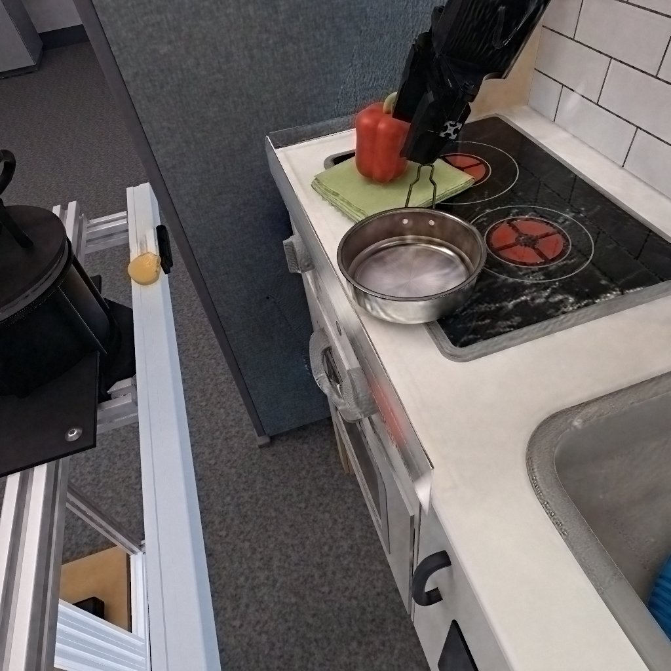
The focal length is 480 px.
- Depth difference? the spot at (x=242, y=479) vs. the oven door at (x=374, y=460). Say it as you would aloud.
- Fifty-five centimetres
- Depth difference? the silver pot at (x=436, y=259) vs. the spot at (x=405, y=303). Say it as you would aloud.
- Six centimetres
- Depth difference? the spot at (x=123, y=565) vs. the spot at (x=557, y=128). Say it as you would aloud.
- Thirty-five centimetres
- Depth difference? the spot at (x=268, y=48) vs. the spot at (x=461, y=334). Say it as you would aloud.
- Twenty-seven centimetres
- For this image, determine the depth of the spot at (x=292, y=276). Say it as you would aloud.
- Seventy-nine centimetres
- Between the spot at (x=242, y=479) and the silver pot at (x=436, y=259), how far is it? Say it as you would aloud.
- Seventy-eight centimetres
